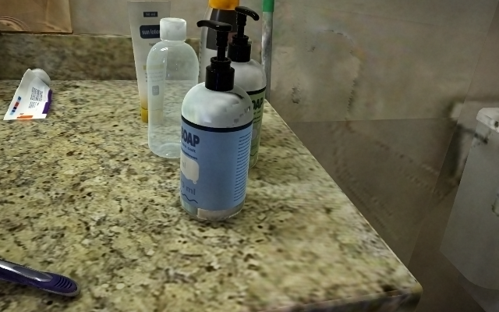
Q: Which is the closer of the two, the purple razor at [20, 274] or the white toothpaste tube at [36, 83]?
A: The purple razor, I think.
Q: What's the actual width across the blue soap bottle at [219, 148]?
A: 6.4 cm
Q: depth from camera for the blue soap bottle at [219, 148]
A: 38.0 cm from the camera.
